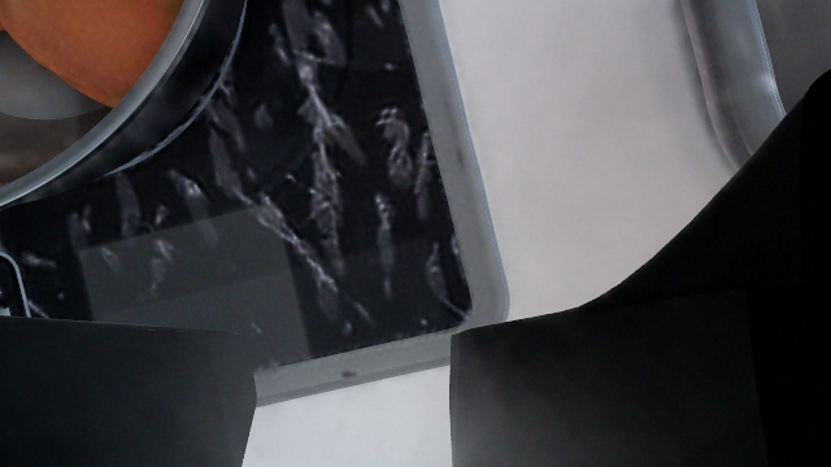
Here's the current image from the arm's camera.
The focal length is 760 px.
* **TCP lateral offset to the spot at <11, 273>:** left: 8 cm
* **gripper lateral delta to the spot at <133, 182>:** left: 5 cm
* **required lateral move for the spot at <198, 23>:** left
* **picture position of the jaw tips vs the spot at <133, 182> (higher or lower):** lower
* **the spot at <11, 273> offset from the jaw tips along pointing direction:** 7 cm
